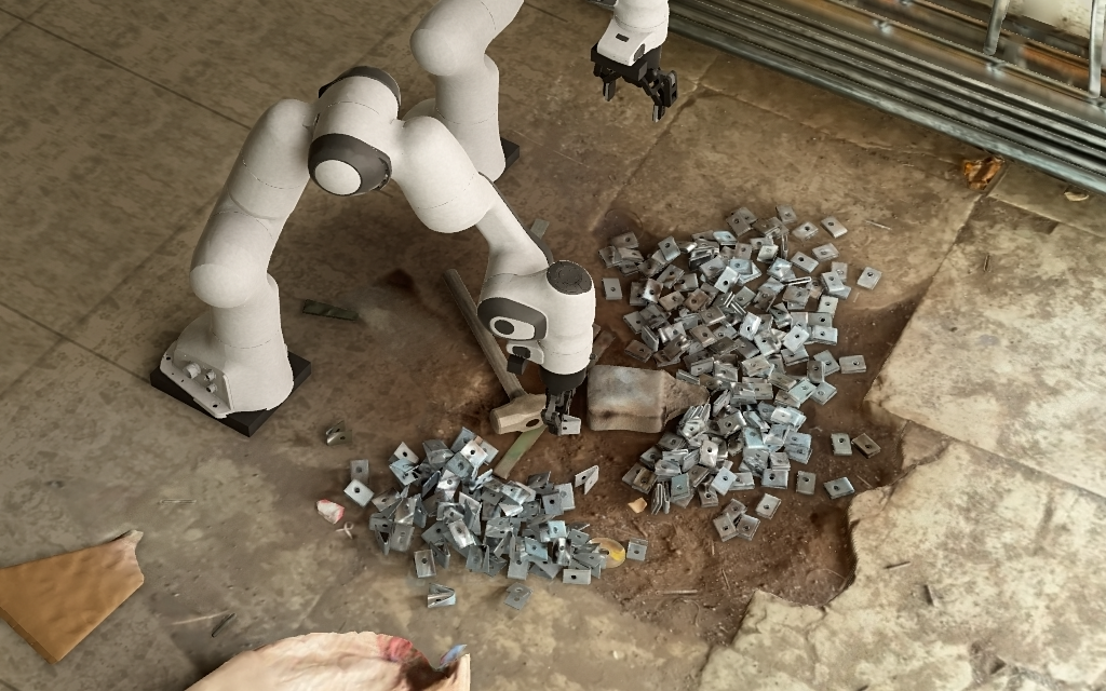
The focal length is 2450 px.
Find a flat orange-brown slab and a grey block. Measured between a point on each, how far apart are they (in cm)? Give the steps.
Flat orange-brown slab: at (42, 598), depth ≈ 372.5 cm
Grey block: at (625, 397), depth ≈ 404.5 cm
Offset in the image plane ≈ 94.6 cm
Depth offset = 404.5 - 372.5 = 32.0 cm
Straight-line distance = √(offset in the image plane² + depth offset²) = √(94.6² + 32.0²) = 99.9 cm
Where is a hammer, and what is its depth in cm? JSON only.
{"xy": [524, 403], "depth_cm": 401.8}
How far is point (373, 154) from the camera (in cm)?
349.6
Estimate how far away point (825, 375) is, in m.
4.151
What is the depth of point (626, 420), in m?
4.039
